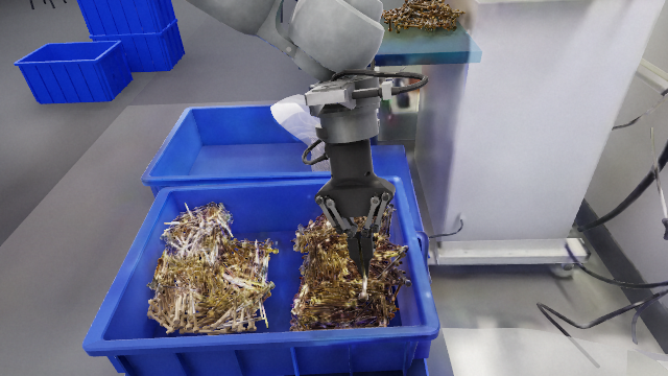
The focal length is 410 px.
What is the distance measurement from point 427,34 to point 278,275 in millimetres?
745

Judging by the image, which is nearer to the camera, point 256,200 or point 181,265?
point 181,265

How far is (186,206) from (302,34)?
0.666 metres

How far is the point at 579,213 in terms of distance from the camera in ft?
5.519

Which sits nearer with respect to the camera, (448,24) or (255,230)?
(255,230)

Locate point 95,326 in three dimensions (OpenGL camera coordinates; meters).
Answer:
(-0.380, -0.220, -0.659)

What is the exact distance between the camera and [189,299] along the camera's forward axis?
2.460ft

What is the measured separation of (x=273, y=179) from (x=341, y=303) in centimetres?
36.4

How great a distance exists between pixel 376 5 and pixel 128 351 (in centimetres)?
59.9

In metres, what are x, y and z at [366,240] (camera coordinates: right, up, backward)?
(0.039, -0.062, -0.489)

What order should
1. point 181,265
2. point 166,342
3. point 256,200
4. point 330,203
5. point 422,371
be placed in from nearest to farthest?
point 330,203 < point 166,342 < point 422,371 < point 181,265 < point 256,200

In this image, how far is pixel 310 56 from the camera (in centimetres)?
39.9

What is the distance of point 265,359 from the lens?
0.685 metres

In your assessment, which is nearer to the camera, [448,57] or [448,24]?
[448,57]

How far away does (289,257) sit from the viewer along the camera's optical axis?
944 mm

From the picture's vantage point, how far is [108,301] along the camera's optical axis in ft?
2.287

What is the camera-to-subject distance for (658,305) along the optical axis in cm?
126.7

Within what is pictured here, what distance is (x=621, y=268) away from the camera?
4.702 feet

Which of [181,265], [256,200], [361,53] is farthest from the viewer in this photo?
[256,200]

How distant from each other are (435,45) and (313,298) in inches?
27.59

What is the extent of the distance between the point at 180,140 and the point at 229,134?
181 millimetres

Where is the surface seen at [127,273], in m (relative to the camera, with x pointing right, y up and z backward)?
(-0.372, -0.154, -0.746)

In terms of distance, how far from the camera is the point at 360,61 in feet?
1.329
